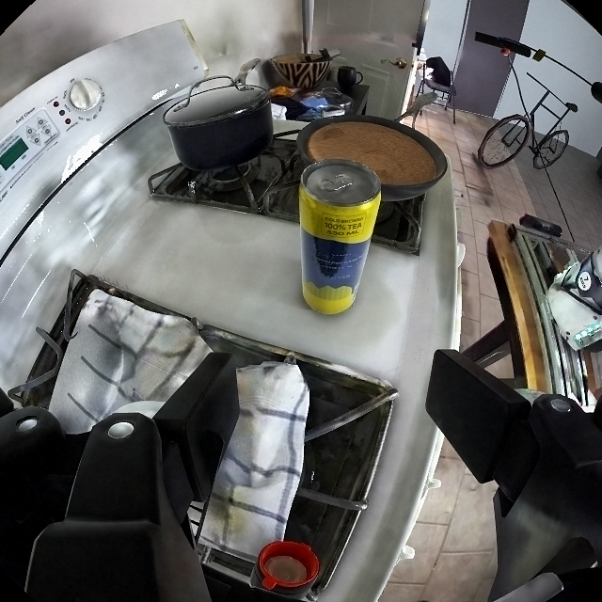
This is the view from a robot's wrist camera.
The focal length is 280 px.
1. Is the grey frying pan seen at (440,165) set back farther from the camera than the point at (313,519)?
yes
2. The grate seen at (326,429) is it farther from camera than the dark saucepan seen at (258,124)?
no
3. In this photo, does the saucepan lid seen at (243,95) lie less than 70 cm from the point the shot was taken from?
yes
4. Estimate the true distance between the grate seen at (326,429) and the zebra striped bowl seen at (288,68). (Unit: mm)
That's roughly 1297 mm.
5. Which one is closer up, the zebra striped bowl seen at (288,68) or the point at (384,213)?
That's the point at (384,213).
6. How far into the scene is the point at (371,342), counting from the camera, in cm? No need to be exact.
It's roughly 27 cm from the lens.
